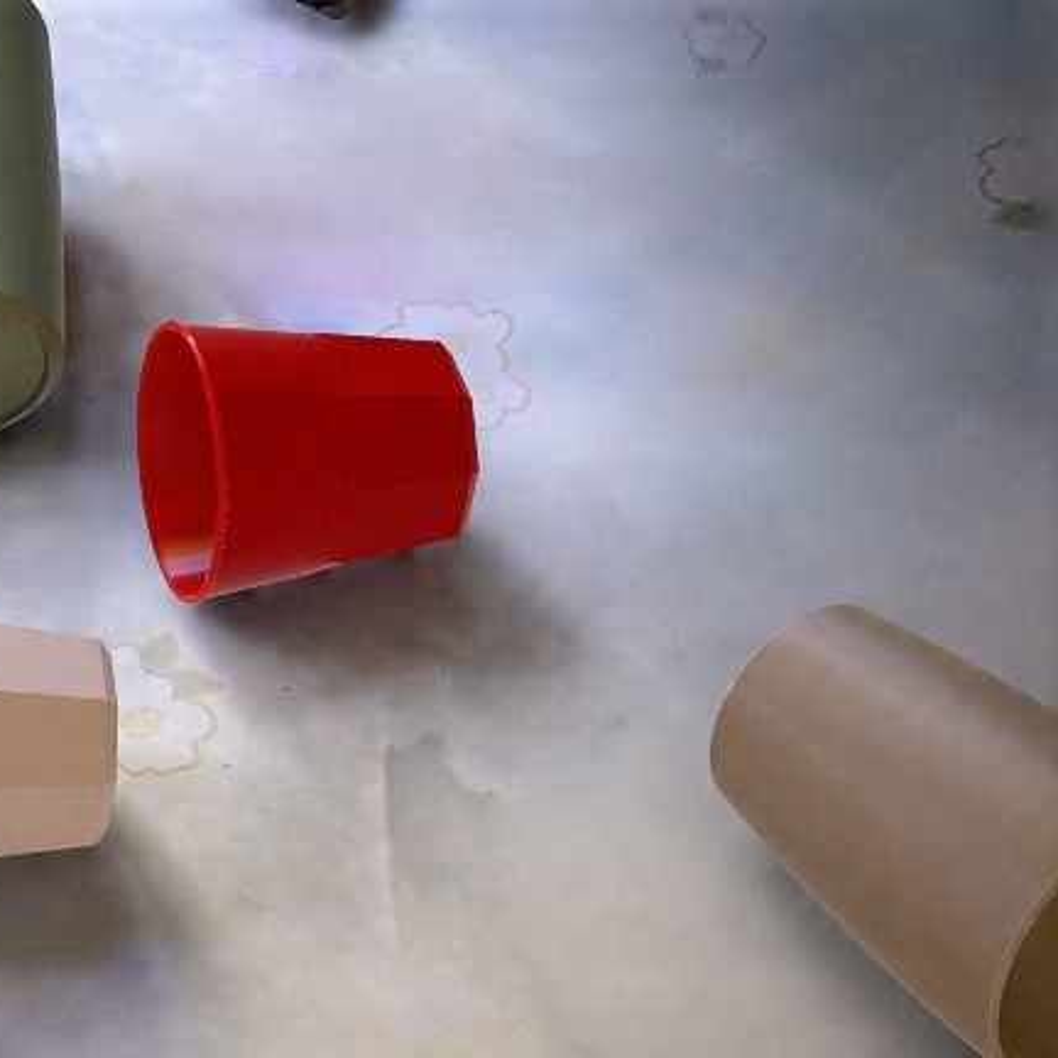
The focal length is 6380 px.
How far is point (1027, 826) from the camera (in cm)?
132.5
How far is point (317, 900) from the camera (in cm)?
140.2
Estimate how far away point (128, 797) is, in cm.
142.5
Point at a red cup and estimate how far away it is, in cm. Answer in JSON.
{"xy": [282, 432], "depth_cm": 143.3}
